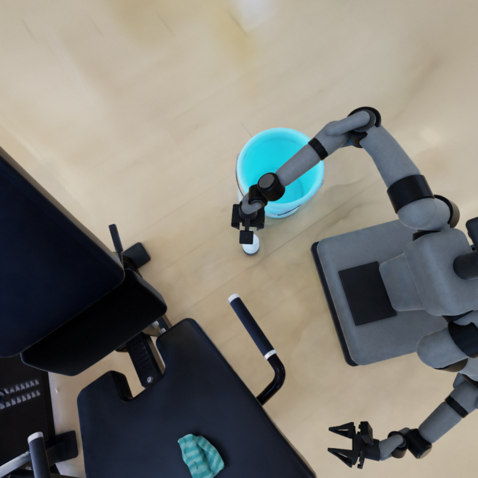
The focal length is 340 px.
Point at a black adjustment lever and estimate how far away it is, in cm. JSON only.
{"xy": [119, 244], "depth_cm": 92.3}
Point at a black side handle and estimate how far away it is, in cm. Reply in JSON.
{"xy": [40, 454], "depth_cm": 83.2}
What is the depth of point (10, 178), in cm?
51.4
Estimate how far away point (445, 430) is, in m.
1.003
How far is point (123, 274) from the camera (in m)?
0.726
